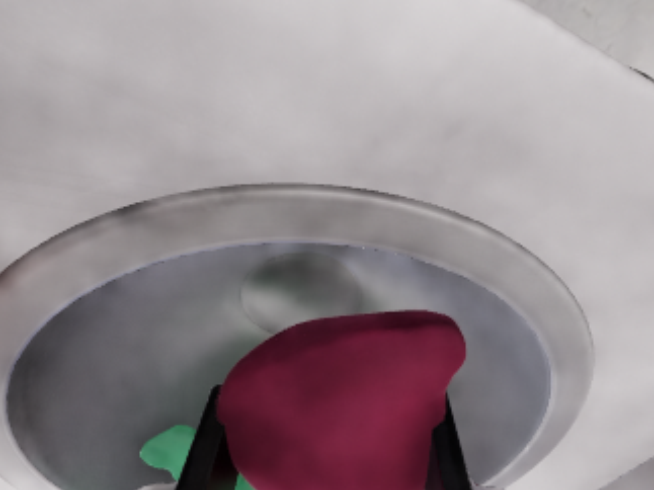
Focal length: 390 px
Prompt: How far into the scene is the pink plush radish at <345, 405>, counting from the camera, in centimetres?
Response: 8.6 centimetres

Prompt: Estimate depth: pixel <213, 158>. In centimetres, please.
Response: 6.1 centimetres

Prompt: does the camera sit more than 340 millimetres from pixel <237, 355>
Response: No

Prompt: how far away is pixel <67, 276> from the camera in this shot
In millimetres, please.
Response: 71 millimetres

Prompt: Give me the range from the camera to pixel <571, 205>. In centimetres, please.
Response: 6.8 centimetres

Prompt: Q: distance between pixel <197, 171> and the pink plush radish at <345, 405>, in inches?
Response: 2.3 inches

